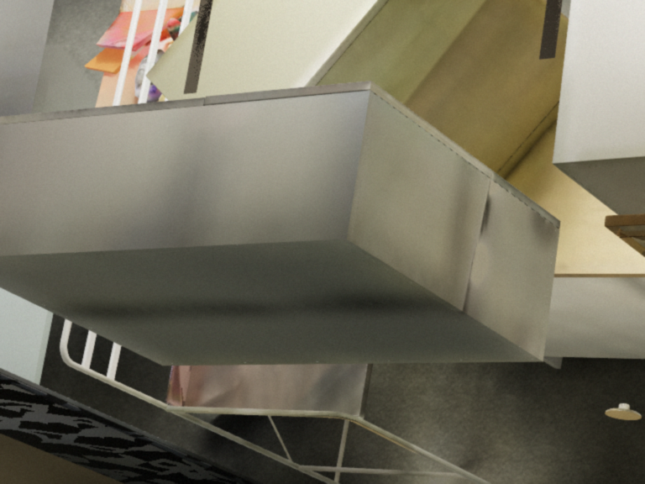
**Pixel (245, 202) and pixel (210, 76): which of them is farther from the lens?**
Farther: pixel (210, 76)

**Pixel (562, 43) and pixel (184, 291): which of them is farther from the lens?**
Farther: pixel (562, 43)

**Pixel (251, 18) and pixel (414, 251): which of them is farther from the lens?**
Farther: pixel (251, 18)

